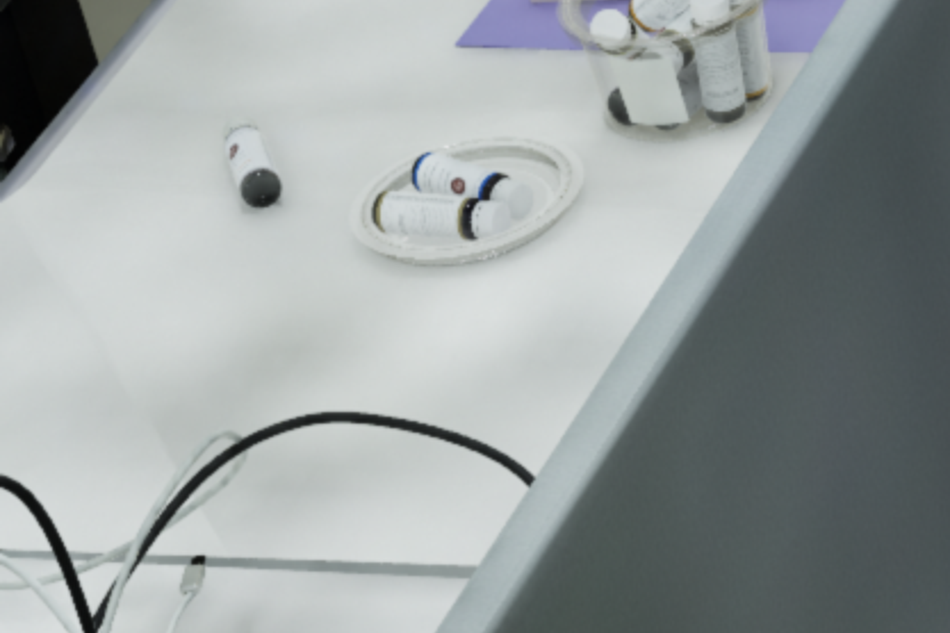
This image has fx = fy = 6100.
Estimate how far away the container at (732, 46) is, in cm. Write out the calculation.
Physical span ≈ 10.1 cm
Edges: (588, 61), (762, 18)
Span in pixels = √((762 - 588)² + (61 - 18)²) = 179 px
Distance = focal length × physical span / span in pixels = 6100 × 10.1 / 179 = 344.2 cm
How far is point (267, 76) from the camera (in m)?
3.604
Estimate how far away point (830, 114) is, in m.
2.607
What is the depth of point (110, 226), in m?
3.483
